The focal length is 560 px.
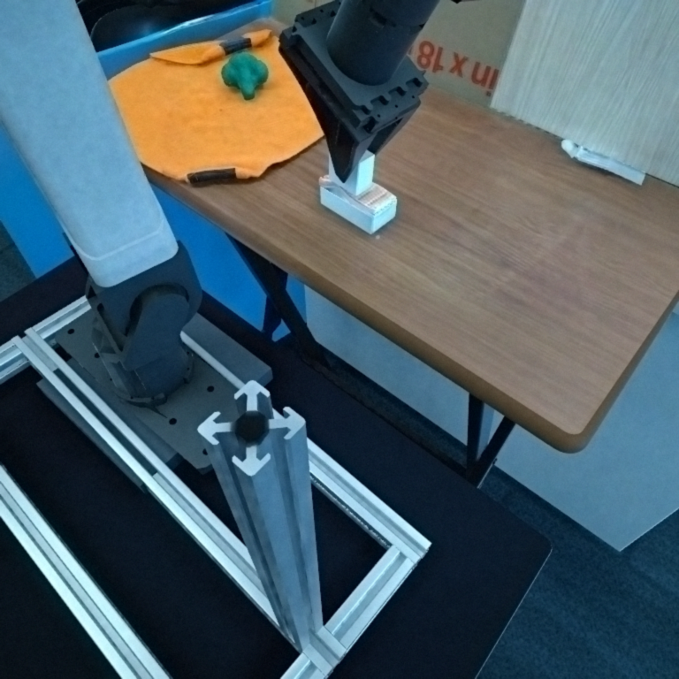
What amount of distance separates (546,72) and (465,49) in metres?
0.102

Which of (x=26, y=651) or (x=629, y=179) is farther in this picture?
(x=629, y=179)

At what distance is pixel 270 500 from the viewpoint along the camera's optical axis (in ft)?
0.499

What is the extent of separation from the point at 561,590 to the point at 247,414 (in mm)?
1138

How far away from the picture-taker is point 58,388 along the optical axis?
462mm

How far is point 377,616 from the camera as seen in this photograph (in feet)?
1.253

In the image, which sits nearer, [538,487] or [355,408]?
[355,408]

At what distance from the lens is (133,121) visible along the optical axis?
0.638m

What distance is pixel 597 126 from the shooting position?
1.967 feet

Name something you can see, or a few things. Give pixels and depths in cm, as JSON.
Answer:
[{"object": "white block", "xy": [355, 180], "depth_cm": 49.3}, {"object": "green broccoli", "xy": [247, 65], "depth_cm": 65.2}]

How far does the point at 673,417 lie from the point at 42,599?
782 millimetres

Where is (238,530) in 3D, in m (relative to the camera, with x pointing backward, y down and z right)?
(-0.416, 0.143, -0.076)

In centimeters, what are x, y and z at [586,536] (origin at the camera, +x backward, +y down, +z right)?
(-114.0, 40.2, 50.6)

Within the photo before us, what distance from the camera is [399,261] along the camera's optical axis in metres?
0.510

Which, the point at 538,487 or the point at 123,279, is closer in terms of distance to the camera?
the point at 123,279

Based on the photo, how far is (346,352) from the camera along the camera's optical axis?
130.2 centimetres

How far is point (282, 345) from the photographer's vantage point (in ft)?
4.678

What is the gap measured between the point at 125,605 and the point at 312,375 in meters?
0.227
